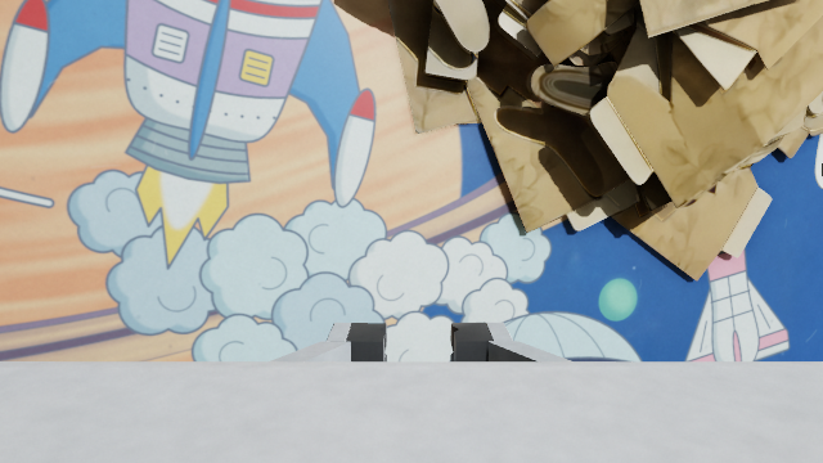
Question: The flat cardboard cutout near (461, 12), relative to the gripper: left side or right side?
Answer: right

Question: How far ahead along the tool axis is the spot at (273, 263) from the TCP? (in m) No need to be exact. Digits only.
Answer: 0.07

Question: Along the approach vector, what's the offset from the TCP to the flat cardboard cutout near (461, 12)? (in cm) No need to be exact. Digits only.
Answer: 7

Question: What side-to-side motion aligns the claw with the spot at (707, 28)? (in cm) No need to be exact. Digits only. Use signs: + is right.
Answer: 11

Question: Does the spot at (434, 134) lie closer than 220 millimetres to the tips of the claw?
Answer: yep

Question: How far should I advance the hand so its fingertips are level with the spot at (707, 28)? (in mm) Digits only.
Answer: 62

